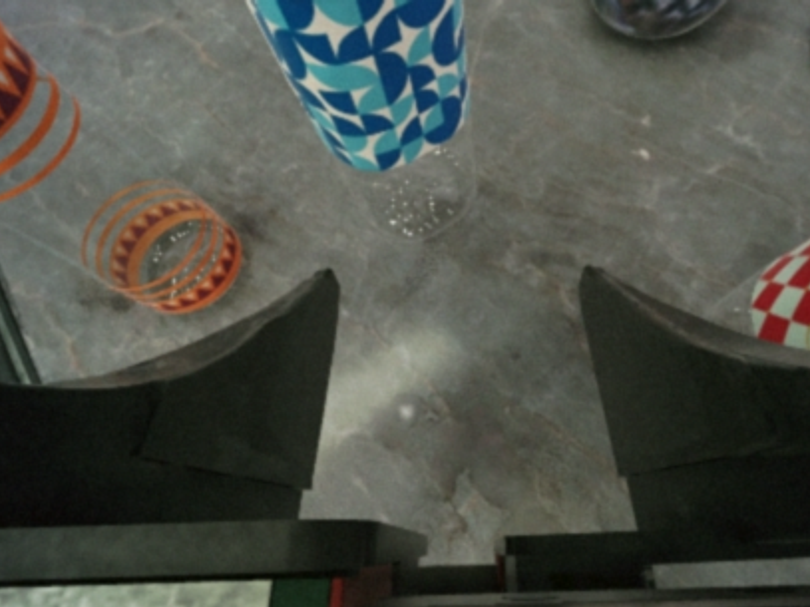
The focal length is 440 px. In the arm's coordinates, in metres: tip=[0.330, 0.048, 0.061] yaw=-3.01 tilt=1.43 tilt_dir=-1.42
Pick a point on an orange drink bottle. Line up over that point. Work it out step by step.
Orange drink bottle: pixel (10, 174)
Where the gripper would land: (475, 345)
Gap right in the image ≈ -0.148 m
Gap up in the image ≈ 0.033 m
Image right, in the arm's axes = (cos(yaw), sin(yaw)) = (cos(-3.01), sin(-3.01)) = (-0.991, -0.131)
Image up, in the arm's axes = (-sin(yaw), cos(yaw)) = (0.131, -0.991)
Move = gap right × image right + gap up × image up = -0.148 × (-0.991, -0.131) + 0.033 × (0.131, -0.991) = (0.151, -0.013) m
Target = tip + move = (0.330, 0.048) + (0.151, -0.013) = (0.481, 0.035) m
Distance to move = √(0.151² + (-0.013)²) = 0.152 m
Lined up before the move (within 0.02 m)? 0.152 ≥ 0.02, so no
